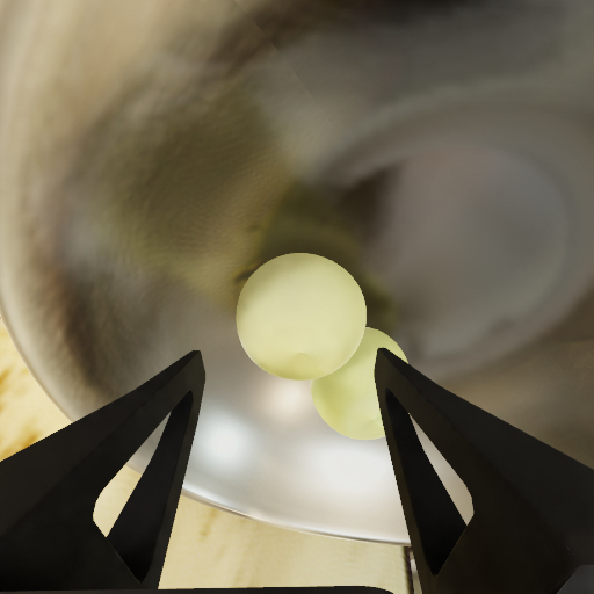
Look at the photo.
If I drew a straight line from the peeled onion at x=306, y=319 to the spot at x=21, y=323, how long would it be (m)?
0.08 m
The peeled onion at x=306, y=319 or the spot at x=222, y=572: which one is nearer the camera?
the peeled onion at x=306, y=319
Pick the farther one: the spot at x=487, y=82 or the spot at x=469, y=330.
the spot at x=469, y=330
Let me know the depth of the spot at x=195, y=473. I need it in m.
0.15 m
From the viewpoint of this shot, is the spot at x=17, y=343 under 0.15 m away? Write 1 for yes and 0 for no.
1
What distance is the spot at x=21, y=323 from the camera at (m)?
0.07 m
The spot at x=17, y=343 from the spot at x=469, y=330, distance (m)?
0.19 m
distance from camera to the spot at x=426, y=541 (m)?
0.08 m
